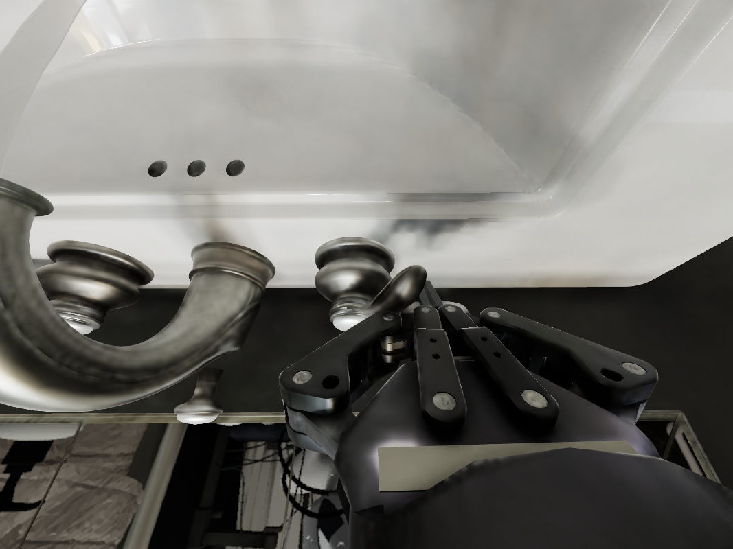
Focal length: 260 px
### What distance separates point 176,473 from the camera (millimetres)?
178 mm

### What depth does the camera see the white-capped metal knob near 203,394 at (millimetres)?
177 mm

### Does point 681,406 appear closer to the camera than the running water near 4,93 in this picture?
No

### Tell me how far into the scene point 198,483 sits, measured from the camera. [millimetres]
175 mm

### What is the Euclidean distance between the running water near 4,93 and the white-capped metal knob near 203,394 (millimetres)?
163 mm

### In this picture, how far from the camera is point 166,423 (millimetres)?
194 mm

